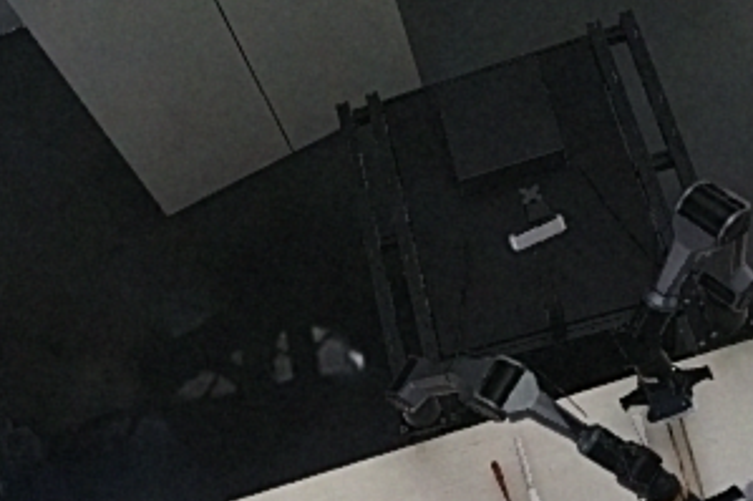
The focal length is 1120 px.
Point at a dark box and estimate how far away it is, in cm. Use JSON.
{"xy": [509, 129], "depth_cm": 239.0}
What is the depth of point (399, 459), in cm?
221.5
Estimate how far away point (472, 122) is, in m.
2.427
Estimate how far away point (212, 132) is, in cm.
330.7
